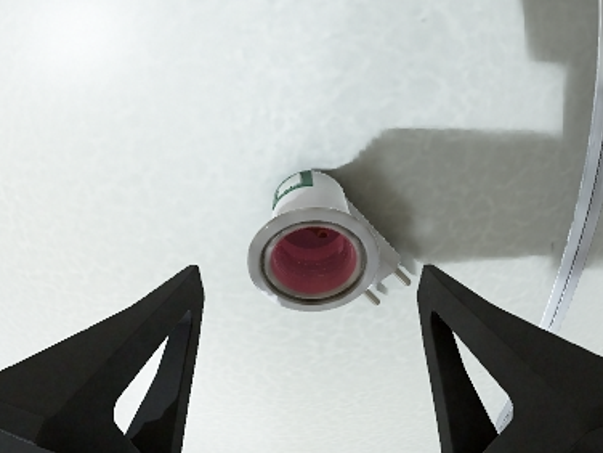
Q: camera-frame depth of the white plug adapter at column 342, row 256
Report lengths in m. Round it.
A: ~0.15m
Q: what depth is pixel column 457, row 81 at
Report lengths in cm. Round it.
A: ~14cm
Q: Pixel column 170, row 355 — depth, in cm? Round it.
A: ~10cm
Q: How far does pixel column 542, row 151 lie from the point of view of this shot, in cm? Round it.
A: ~16cm
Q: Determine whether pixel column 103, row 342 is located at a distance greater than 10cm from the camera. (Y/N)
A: N
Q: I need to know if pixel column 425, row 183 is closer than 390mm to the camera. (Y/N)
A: Y
